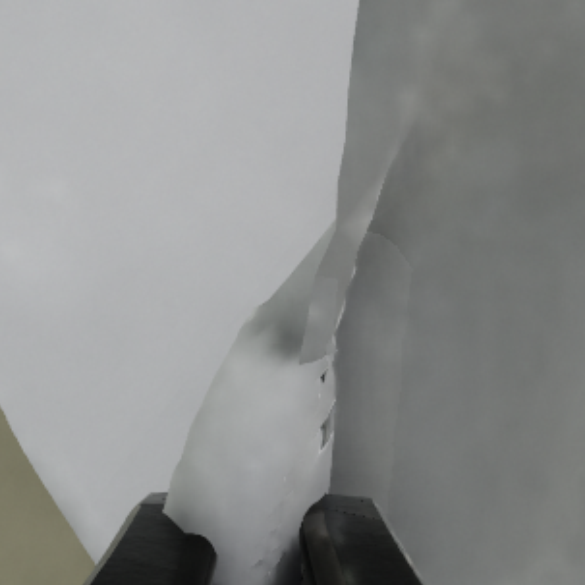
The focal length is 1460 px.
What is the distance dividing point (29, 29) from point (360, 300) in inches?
6.04

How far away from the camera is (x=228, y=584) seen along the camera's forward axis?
11.2 centimetres

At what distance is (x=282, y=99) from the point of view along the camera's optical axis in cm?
27.1

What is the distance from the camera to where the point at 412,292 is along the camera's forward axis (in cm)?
12.4

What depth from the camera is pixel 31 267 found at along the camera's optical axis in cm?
26.5

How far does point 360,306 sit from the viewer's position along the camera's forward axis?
122 millimetres

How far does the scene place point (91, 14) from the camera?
0.259m

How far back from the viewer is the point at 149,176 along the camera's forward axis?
26.8 centimetres

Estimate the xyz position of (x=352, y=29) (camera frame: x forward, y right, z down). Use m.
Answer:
(0.271, 0.011, -0.049)

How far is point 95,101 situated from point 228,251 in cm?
3.8

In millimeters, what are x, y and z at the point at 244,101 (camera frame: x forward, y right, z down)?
(269, -9, -35)

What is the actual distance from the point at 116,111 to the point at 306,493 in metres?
0.159

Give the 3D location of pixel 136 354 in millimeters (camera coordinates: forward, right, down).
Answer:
(274, -29, 11)

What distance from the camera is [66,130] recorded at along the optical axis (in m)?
0.263

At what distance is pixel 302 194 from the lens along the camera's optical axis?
276 millimetres
